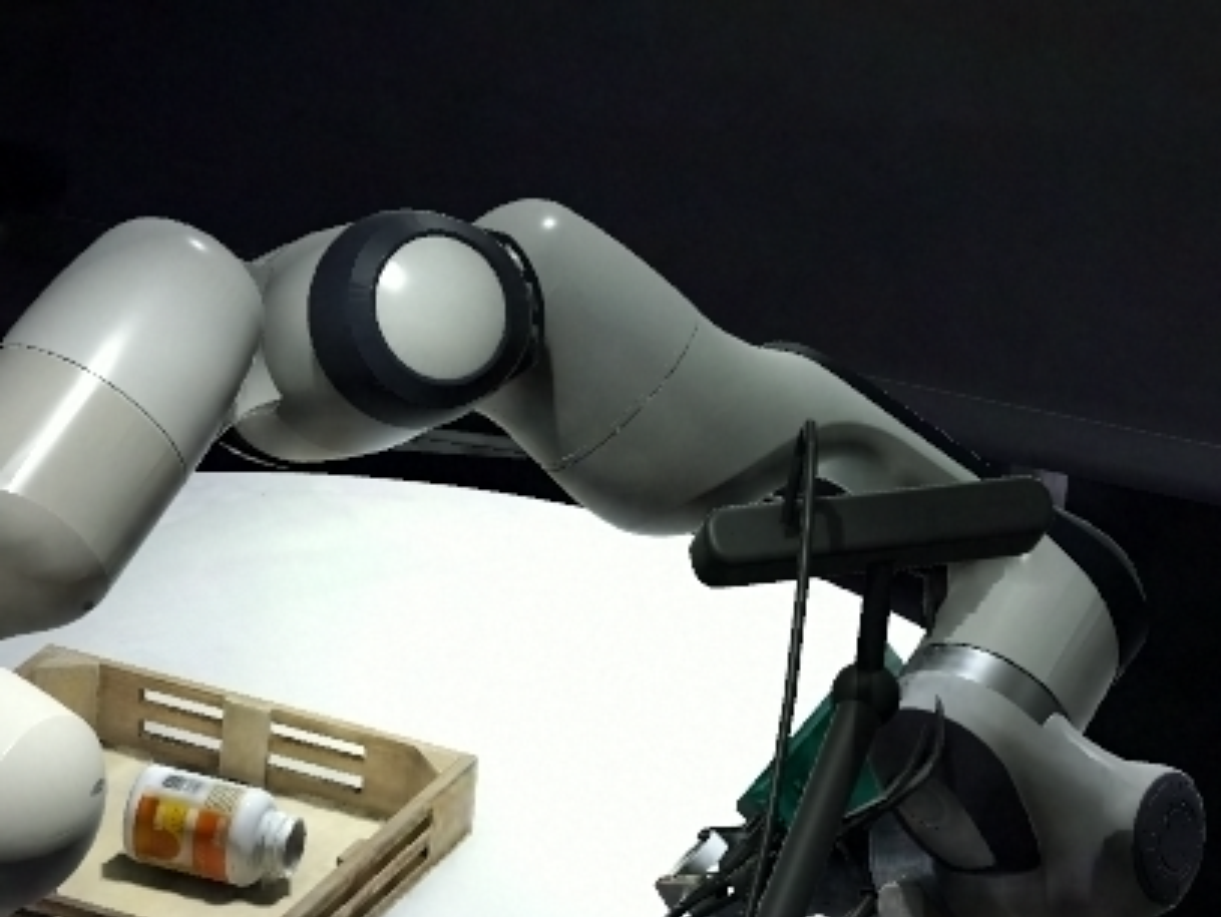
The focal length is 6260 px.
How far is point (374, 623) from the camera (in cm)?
391.0
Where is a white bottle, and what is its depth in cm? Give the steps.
Pixel: (202, 816)
Endpoints: (126, 807), (303, 850)
Apparent size = √((303 - 126)² + (850 - 807)²) = 182 px
Actual size ≈ 10.3 cm
Distance = focal length × actual size / apparent size = 6260 × 10.3 / 182 = 354.3 cm
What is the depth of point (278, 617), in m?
3.904
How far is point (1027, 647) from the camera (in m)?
3.162
